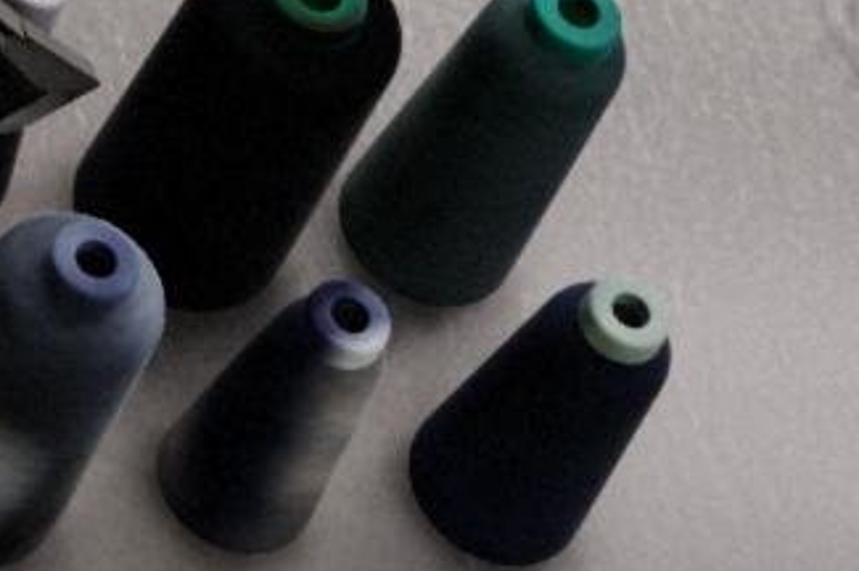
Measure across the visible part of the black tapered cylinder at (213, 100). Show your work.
Physical span ≈ 6.0 cm
Endpoints: (148, 58), (333, 178)
Span in the image = √((333 - 148)² + (178 - 58)²) = 221 px
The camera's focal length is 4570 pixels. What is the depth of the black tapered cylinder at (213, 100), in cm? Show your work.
Depth = focal length × physical span / span in the image = 4570 × 6.0 / 221 = 124.1 cm
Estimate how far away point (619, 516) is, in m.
1.293
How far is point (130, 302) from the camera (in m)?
1.148
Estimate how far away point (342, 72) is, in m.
1.215
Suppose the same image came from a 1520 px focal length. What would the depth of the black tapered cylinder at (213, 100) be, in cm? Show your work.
Depth = focal length × physical span / span in the image = 1520 × 6.0 / 221 = 41.3 cm
